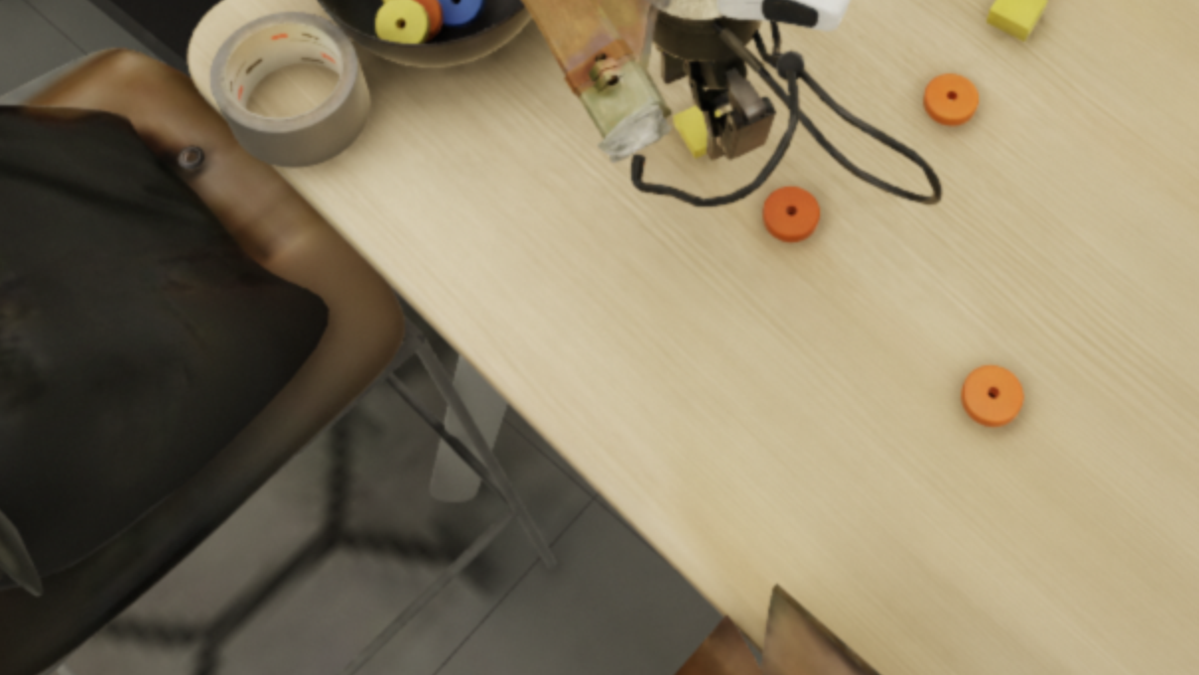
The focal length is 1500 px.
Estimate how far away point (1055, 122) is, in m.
1.021
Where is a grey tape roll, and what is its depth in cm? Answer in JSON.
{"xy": [288, 145], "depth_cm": 96.9}
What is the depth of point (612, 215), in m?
0.980
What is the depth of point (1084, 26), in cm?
106.1
